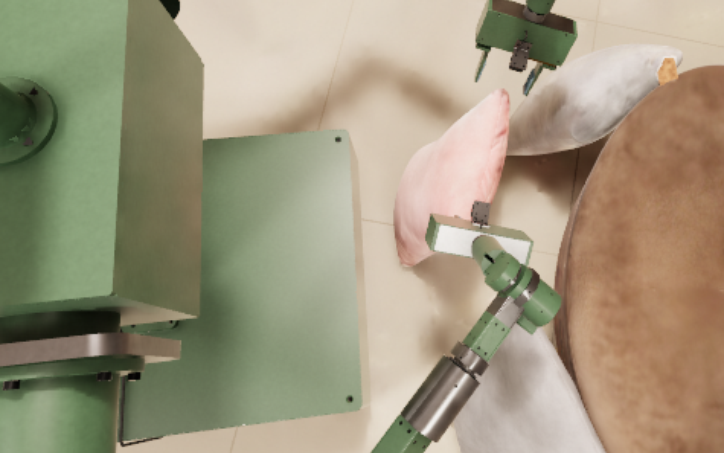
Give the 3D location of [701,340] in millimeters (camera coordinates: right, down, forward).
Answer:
(537, 185, 1070)

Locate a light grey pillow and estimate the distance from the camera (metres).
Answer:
(576, 102), 1.242 metres

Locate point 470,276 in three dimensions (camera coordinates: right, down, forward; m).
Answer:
(0.241, 0.108, 1.553)

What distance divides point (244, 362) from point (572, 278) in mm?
579

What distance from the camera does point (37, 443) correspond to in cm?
59.0

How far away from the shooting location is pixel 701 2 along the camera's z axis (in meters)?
1.626

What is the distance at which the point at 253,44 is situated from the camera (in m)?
1.710

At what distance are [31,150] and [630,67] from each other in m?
0.990

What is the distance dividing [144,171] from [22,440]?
206 mm

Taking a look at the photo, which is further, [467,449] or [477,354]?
[467,449]

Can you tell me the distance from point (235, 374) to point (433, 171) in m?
0.481

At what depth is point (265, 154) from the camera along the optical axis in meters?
1.395

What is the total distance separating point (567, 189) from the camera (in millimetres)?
1568

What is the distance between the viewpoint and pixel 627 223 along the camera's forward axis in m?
1.125

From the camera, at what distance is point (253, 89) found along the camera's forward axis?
1.687 metres

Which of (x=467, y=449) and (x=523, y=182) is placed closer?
(x=467, y=449)

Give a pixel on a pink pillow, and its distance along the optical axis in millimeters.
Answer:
(464, 156), 1238 millimeters

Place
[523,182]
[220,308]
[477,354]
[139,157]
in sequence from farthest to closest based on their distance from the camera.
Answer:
[523,182]
[220,308]
[477,354]
[139,157]

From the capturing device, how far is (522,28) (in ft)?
3.569
